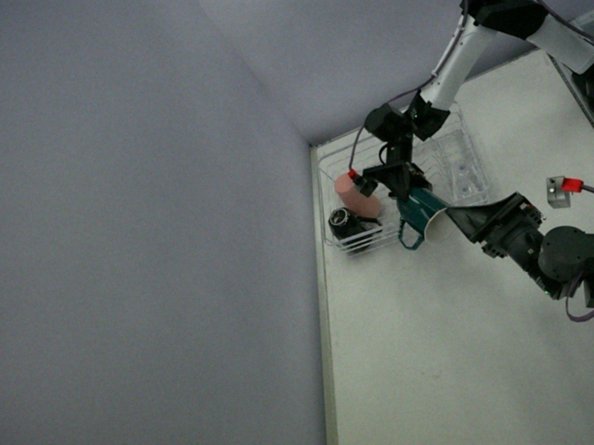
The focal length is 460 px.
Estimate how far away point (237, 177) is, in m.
1.060
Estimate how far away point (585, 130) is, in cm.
105.8
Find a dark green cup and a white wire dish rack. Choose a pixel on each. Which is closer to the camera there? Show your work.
Dark green cup: at (415, 212), depth ≈ 89.0 cm
White wire dish rack: at (458, 200), depth ≈ 100.0 cm
Compare the depths: 89.0 < 100.0
Closer to the camera: dark green cup
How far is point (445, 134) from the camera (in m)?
1.270
